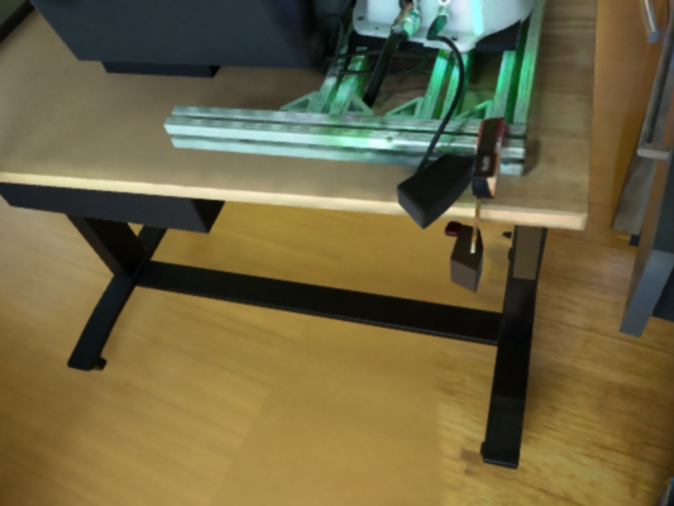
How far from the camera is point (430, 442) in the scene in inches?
52.66

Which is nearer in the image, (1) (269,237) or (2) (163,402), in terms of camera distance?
(2) (163,402)

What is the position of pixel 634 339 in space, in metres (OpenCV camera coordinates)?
(0.707, 0.206, 1.397)

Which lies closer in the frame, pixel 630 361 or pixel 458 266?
pixel 458 266

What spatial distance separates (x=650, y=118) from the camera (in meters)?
0.702

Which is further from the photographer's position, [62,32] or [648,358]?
[648,358]

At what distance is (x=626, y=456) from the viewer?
4.094ft

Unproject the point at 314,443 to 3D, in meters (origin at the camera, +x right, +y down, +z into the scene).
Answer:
(-0.054, 0.450, 1.384)

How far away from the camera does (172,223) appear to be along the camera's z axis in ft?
3.228

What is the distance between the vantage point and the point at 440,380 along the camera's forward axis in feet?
4.666

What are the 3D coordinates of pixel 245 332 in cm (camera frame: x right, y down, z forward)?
(-25.0, 21.7, 160.4)

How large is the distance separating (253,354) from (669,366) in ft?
3.301

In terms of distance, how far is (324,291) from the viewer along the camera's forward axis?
149.7 cm

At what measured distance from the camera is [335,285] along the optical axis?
1.644 m

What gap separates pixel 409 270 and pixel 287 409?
503 mm

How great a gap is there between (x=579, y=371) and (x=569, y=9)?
0.884m

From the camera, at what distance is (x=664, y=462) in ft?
4.028

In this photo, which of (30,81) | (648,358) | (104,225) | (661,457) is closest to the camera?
(30,81)

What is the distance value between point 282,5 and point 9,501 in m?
1.396

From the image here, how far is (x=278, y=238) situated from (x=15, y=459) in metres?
0.913

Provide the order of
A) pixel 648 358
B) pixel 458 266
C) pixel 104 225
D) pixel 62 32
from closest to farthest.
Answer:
pixel 458 266, pixel 62 32, pixel 648 358, pixel 104 225

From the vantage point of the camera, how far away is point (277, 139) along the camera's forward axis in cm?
67.3

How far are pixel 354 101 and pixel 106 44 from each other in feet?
1.184
